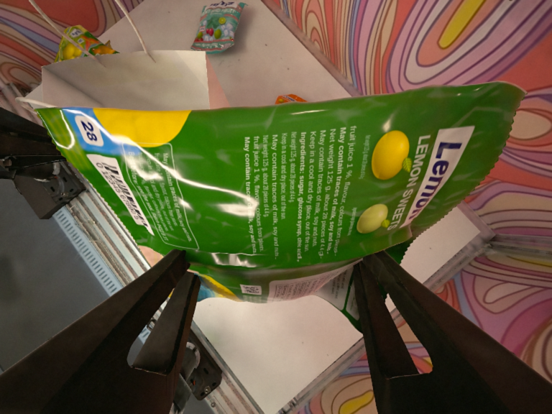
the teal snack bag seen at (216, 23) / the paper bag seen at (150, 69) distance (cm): 36.7
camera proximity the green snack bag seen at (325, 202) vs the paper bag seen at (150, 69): green snack bag
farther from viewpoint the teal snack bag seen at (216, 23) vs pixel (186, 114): teal snack bag seen at (216, 23)
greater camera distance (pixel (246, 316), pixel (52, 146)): pixel (246, 316)
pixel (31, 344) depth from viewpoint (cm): 48.3
